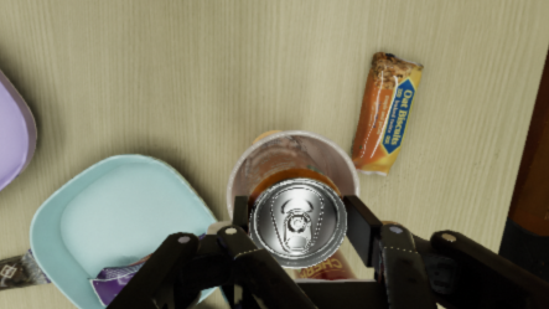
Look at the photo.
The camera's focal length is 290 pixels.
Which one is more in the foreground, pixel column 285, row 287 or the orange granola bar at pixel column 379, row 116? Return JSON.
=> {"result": "pixel column 285, row 287"}
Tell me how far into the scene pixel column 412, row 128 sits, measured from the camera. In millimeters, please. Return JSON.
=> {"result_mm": 325}
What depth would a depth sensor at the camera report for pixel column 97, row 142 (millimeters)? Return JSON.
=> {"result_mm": 290}
